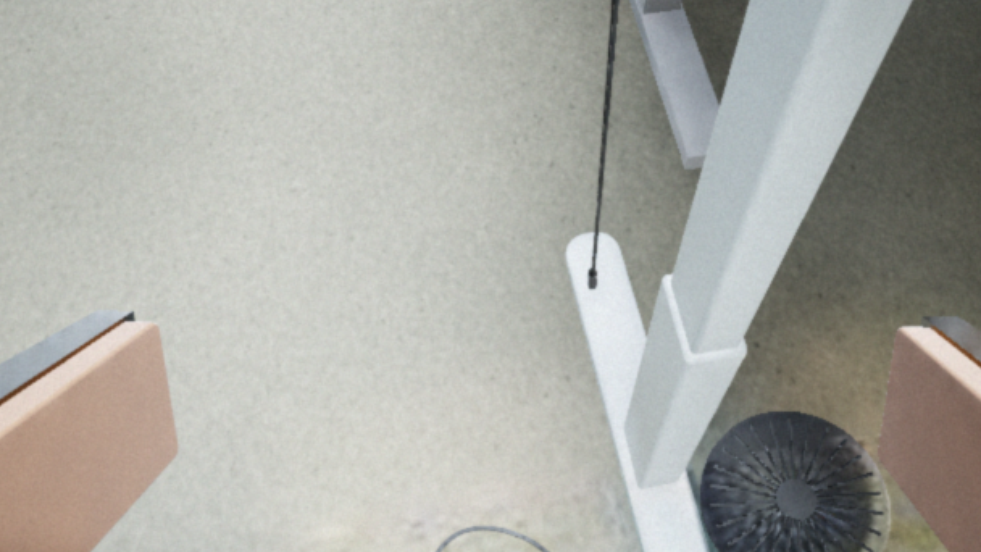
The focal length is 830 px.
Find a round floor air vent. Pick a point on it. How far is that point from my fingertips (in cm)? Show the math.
Where the fingertips would meet: at (529, 390), depth ≈ 8.6 cm
Round floor air vent: at (791, 473), depth ≈ 97.1 cm
Forward = object depth - fingertip depth = 97.1 - 8.6 = 88.5 cm
Right of the fingertips ≈ 27.4 cm
Down from the fingertips ≈ 16.6 cm
Total distance = sqrt(forward^2 + right^2 + down^2) = sqrt(88.5^2 + 27.4^2 + 16.6^2) = 94.1 cm
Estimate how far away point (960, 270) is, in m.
1.120
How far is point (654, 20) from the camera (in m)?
1.278
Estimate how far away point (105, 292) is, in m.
1.090
